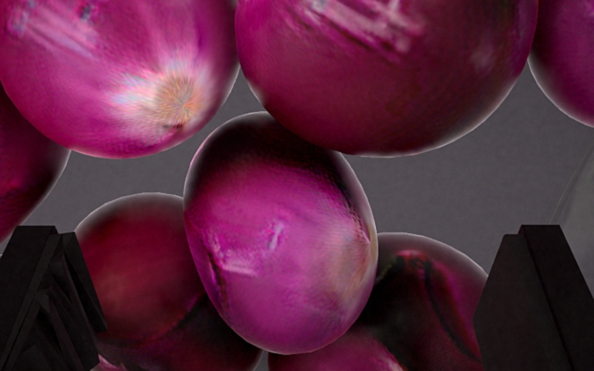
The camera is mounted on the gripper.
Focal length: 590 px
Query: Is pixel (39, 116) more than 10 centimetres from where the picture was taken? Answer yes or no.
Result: Yes
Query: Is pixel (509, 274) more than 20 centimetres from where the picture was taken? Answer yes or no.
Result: No
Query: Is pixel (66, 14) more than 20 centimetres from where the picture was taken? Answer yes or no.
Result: No
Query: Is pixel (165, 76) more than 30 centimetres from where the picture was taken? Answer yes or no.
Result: No
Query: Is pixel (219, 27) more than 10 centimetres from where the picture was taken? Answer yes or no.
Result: Yes
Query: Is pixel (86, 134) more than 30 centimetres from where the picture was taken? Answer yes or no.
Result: No
